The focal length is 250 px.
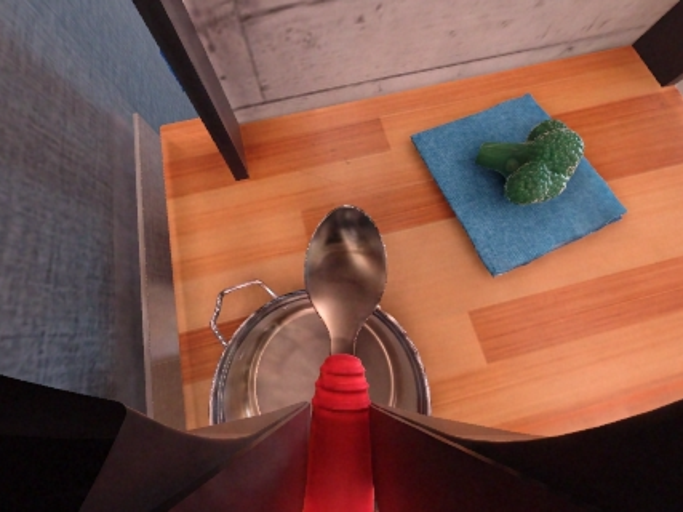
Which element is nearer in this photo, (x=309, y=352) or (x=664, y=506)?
(x=664, y=506)

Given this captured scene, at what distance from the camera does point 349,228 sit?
99mm

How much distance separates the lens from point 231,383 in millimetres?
121

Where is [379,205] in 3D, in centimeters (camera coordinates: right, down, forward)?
(2.5, -3.4, 17.1)

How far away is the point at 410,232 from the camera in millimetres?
167

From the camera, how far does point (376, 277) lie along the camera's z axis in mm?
98

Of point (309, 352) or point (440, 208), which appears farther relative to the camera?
point (440, 208)

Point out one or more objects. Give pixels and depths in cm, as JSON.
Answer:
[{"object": "green vegetable", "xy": [551, 159], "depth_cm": 14.2}, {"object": "spoon", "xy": [341, 250], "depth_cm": 10.1}]

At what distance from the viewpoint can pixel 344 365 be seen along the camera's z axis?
8.2 cm

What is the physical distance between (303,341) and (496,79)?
0.796 ft

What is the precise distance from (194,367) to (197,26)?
7.08 inches

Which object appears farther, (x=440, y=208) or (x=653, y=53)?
(x=653, y=53)

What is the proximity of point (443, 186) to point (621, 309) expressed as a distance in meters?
0.128

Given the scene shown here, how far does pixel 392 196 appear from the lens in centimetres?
17.3

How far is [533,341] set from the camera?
153 millimetres

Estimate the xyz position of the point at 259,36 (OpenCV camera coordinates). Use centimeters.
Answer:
(-4.4, -11.8, 13.3)

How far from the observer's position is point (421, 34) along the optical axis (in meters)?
0.158

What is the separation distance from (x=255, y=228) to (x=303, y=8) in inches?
4.71
